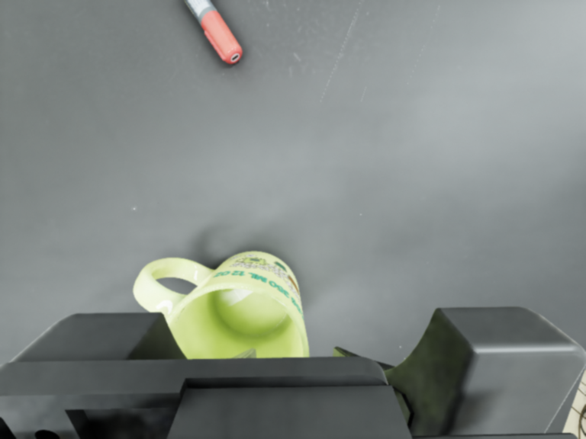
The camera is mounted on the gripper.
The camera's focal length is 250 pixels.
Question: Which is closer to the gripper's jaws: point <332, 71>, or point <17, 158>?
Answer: point <332, 71>

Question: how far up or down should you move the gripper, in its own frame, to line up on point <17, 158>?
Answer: 0.096 metres up

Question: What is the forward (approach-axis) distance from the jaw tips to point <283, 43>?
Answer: roughly 0.154 metres

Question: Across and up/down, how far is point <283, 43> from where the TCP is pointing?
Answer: 0.007 metres to the left, 0.191 metres up

